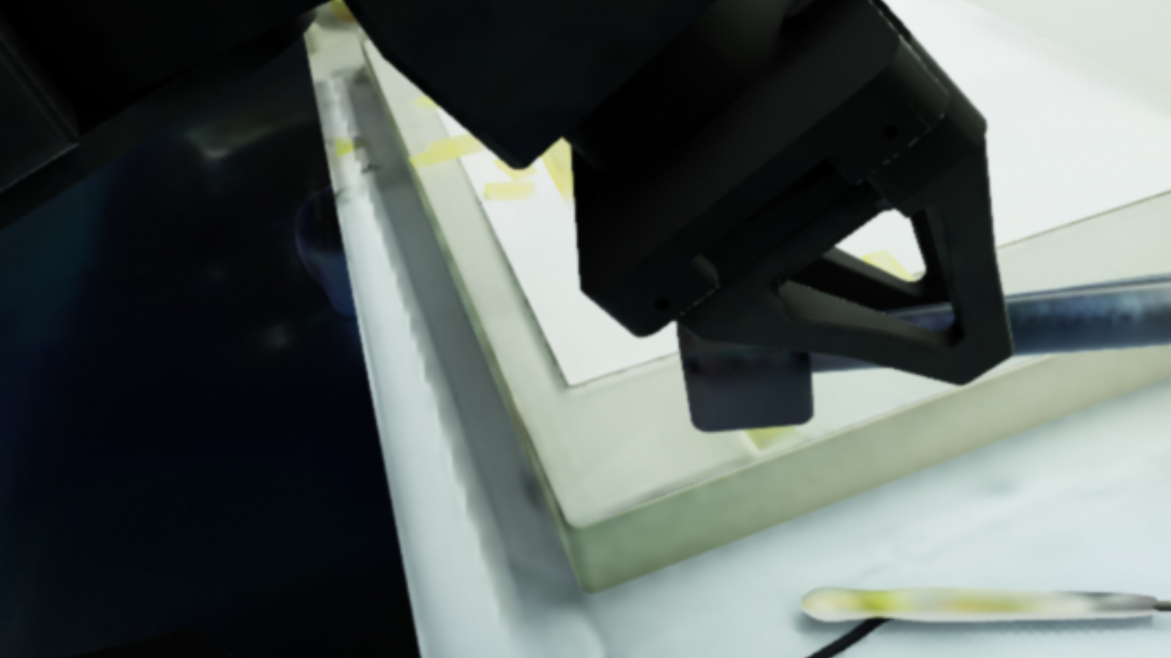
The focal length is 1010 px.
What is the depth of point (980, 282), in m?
0.208
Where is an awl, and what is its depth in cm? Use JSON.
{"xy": [954, 608], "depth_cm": 25.5}
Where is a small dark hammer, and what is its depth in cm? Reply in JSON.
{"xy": [1106, 304], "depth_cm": 22.3}
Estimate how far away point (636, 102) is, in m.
0.174
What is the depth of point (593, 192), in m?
0.194
